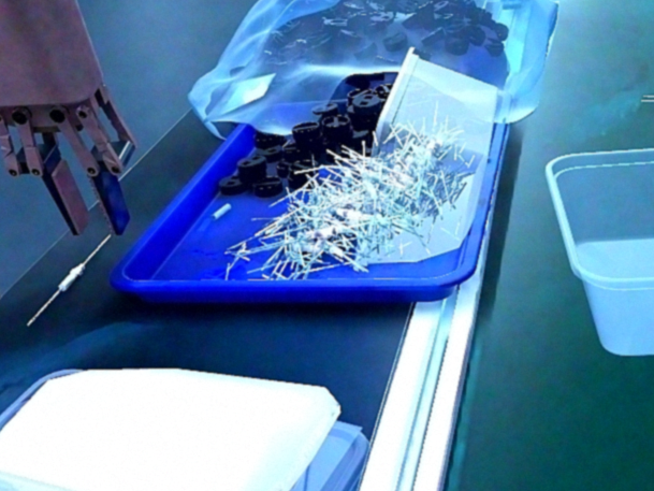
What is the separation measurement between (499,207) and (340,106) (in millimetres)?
245

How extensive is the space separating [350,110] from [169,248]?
23.4 cm

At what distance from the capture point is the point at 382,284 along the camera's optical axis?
627mm

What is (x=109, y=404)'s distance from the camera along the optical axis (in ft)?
1.813

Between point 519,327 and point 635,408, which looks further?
point 519,327

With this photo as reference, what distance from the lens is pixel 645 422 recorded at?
534mm

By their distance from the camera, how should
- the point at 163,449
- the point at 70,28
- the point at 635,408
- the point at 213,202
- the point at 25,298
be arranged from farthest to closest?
the point at 213,202 → the point at 25,298 → the point at 70,28 → the point at 635,408 → the point at 163,449

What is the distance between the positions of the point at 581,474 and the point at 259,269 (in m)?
0.279

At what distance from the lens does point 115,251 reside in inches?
30.80

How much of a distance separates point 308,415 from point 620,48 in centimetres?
76.1

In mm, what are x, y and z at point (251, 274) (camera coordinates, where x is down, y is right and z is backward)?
(21, -55, -709)

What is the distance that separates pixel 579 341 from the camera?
1.998 feet

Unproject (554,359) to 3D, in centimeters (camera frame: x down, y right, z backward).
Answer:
(7.0, 14.0, -59.5)

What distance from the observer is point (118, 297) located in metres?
0.715

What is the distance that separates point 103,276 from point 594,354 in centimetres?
37.3

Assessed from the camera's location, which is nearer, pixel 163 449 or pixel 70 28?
pixel 163 449

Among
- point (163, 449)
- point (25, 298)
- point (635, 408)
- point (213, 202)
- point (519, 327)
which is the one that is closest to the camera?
point (163, 449)

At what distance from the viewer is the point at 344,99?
97.2 cm

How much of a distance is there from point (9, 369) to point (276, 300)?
0.607 ft

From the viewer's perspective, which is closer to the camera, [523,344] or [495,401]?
[495,401]

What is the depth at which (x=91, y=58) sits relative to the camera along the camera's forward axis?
616 millimetres

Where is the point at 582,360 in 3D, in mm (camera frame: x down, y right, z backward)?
(70, 156, -591)

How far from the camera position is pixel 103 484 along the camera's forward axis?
0.492 meters
